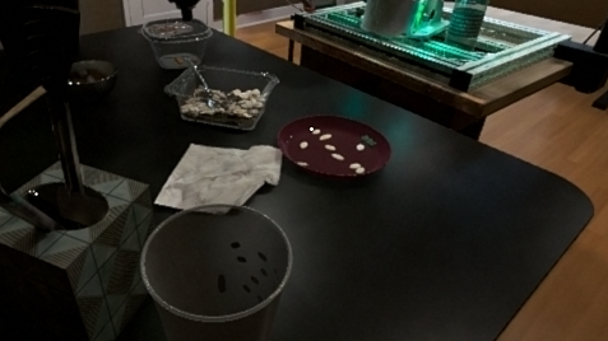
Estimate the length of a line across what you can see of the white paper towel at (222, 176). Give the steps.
Actual size ≈ 16.4 cm
Edge pixels: (169, 176), (279, 176)
Apparent size = 279 − 169 = 110 px
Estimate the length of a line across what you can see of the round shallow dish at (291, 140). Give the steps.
Actual size ≈ 18.3 cm
Edge pixels: (279, 147), (391, 147)
Apparent size = 391 − 279 = 112 px
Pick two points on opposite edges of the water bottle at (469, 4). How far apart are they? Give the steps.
Actual size ≈ 6.3 cm
Edge pixels: (456, 0), (486, 9)
Apparent size = √((486 − 456)² + (9 − 0)²) = 31 px
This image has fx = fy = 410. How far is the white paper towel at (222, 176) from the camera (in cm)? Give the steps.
Depth = focal length × actual size / apparent size = 410 × 16.4 / 110 = 61.1 cm
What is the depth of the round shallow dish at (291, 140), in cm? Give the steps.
Depth = focal length × actual size / apparent size = 410 × 18.3 / 112 = 67.0 cm
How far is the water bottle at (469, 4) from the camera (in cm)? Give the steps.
Depth = focal length × actual size / apparent size = 410 × 6.3 / 31 = 83.3 cm
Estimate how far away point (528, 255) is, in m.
0.50
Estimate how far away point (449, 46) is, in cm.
89.2
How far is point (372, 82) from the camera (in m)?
0.94
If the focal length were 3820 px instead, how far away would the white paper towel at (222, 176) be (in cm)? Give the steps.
Depth = focal length × actual size / apparent size = 3820 × 16.4 / 110 = 569.5 cm
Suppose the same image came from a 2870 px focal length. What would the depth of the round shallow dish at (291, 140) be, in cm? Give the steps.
Depth = focal length × actual size / apparent size = 2870 × 18.3 / 112 = 468.9 cm
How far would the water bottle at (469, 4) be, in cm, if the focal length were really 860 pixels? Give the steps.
Depth = focal length × actual size / apparent size = 860 × 6.3 / 31 = 174.8 cm
